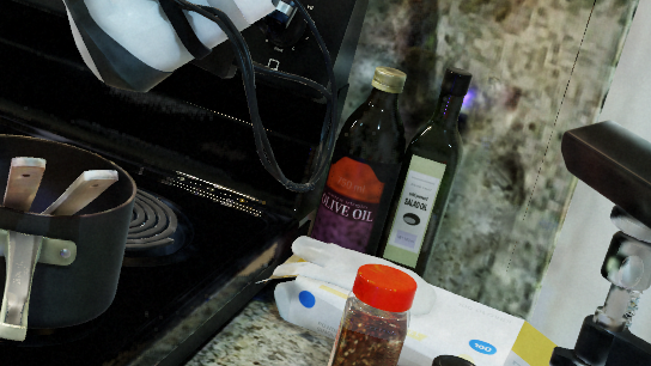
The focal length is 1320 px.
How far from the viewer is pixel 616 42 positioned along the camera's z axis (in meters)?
1.47

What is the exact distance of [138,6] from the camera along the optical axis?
1.04 m

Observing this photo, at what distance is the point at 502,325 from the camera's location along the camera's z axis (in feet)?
4.63

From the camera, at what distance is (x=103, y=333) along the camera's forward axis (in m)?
1.15

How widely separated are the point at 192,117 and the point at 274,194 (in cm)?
13.3

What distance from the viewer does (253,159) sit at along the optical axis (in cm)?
153.4

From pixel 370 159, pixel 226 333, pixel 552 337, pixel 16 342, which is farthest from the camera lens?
pixel 552 337

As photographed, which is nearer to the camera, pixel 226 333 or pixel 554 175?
pixel 226 333

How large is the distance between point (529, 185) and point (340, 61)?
0.26m

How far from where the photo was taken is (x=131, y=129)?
157.2cm

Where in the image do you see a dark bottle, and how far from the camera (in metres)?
[372, 177], 1.472 metres

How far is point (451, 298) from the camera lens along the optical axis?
144.7 cm

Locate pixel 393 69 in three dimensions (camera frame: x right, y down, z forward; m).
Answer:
(0.075, -0.126, 1.483)

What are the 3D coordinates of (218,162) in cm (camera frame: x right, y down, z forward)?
(-12.5, -2.5, 154.7)

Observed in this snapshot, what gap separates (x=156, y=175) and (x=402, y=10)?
0.34 m

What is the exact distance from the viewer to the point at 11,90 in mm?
1609

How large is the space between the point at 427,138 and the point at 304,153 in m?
0.14

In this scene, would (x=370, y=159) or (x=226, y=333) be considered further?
(x=370, y=159)
